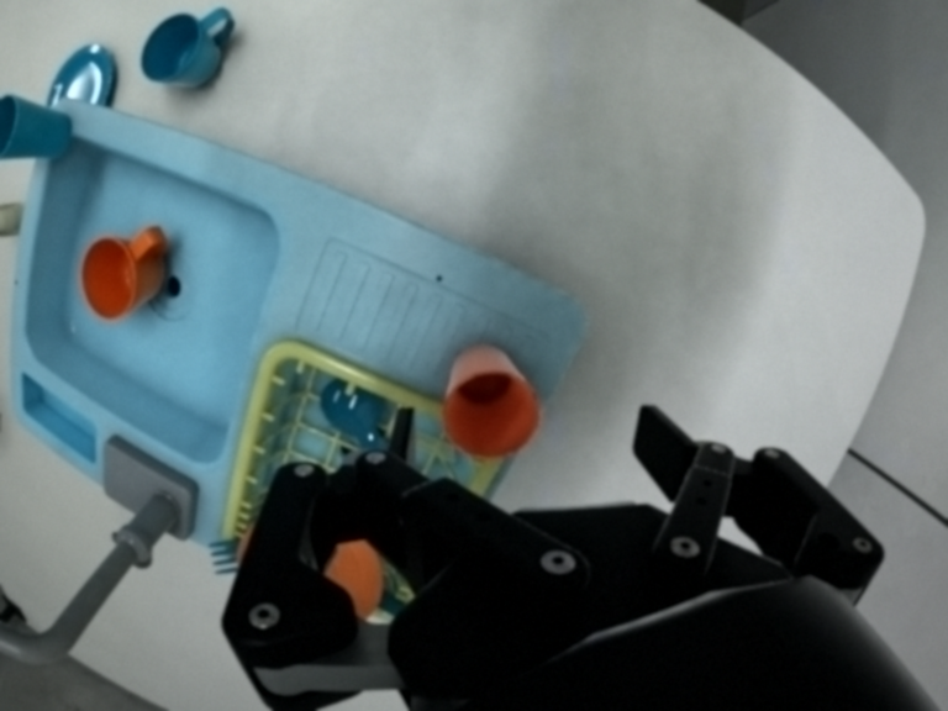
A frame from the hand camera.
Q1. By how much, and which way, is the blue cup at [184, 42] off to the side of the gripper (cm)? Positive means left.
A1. 23.7

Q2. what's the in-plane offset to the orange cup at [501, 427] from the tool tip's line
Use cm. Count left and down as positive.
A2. 0.5, 2.0

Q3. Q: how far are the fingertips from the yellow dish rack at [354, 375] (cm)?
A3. 9.9

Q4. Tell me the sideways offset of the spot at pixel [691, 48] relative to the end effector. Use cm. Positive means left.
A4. -16.3

